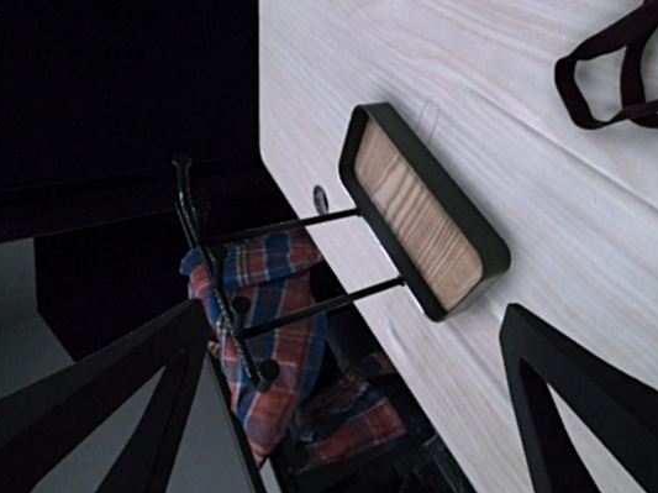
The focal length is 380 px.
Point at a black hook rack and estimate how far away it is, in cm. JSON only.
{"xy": [417, 215], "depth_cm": 35.1}
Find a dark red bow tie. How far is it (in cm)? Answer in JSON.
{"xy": [636, 37], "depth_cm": 16.7}
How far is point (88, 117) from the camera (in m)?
1.215
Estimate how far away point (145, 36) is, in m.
1.146
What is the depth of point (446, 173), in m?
0.314
